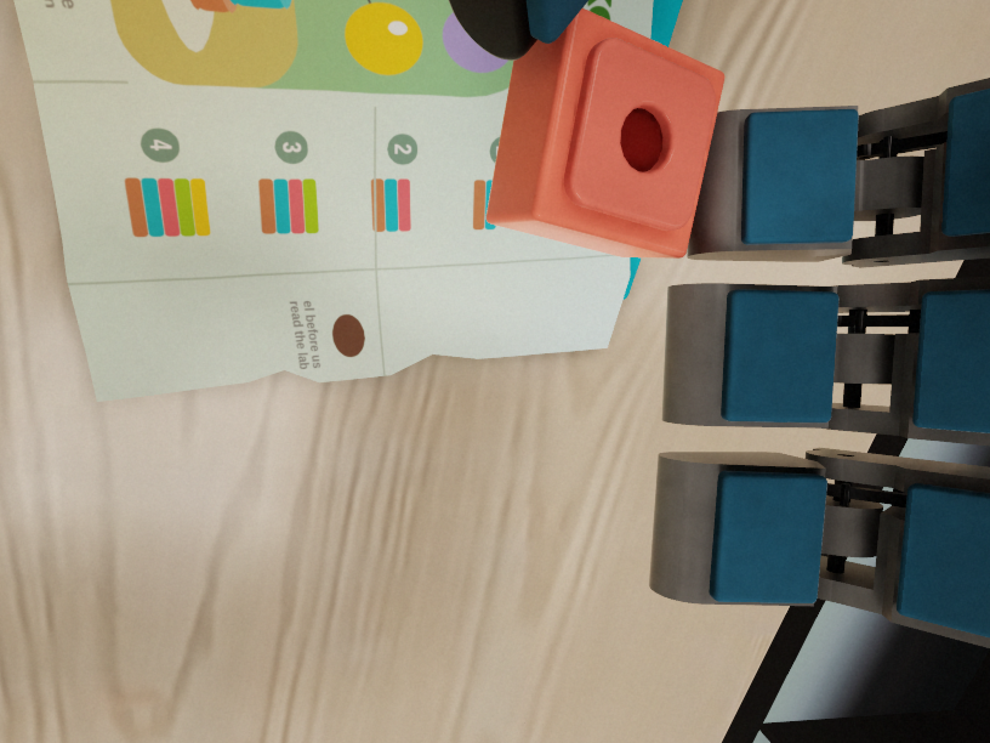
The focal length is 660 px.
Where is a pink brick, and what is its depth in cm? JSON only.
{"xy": [639, 102], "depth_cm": 10.3}
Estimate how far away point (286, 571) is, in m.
0.281
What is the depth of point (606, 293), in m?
0.272
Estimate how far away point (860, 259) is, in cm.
12.3
